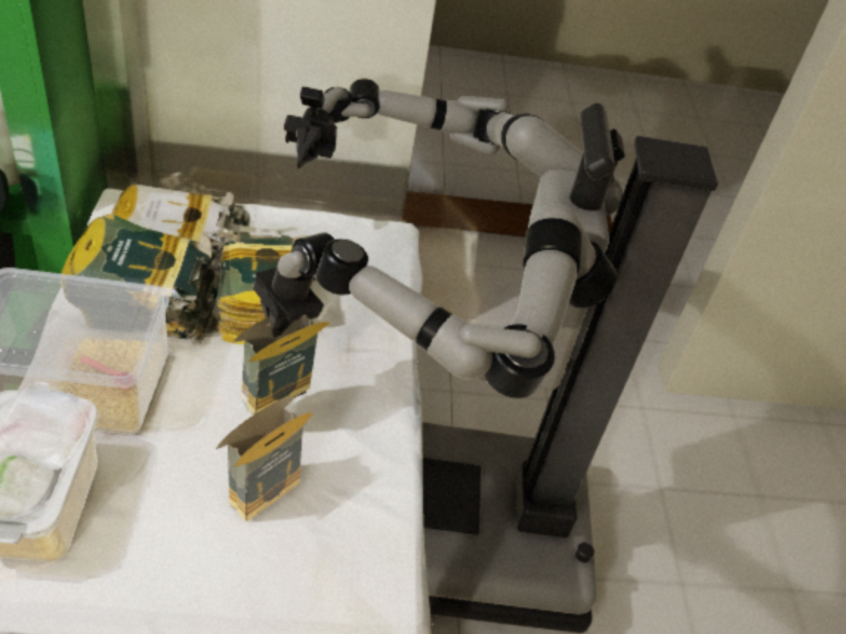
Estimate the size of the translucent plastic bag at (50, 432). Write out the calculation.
Actual span: about 10.9 cm
Opposite edges: (11, 409), (73, 446)
Span in pixels = sqrt((73 - 11)^2 + (446 - 409)^2) = 72 px
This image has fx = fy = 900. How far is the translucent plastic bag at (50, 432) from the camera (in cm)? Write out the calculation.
Depth = focal length * actual span / span in pixels = 900 * 10.9 / 72 = 136.2 cm
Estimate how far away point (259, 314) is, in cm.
167.6
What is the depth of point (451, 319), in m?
1.230
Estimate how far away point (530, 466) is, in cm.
208.4
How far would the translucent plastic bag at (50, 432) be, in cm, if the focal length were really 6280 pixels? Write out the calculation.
Depth = focal length * actual span / span in pixels = 6280 * 10.9 / 72 = 950.7 cm
